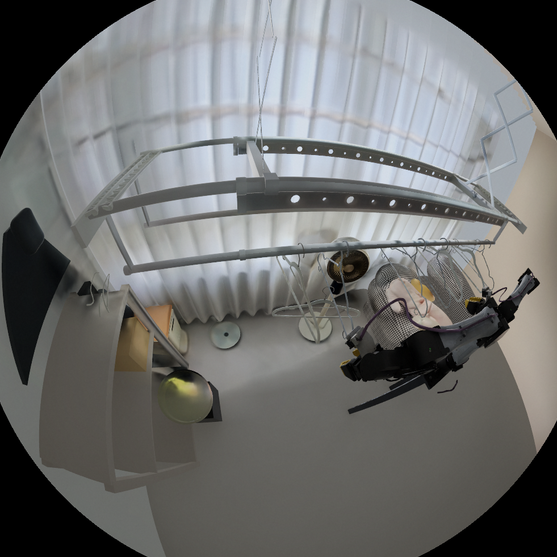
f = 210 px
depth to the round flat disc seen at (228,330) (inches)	73.3
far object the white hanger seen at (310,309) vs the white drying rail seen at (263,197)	white hanger
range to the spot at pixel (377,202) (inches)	16.4
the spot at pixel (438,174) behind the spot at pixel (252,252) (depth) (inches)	8.8
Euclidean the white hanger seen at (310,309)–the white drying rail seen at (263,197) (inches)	13.8
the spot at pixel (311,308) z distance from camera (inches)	23.4
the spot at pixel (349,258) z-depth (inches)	44.0
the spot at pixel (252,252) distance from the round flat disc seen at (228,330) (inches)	57.8
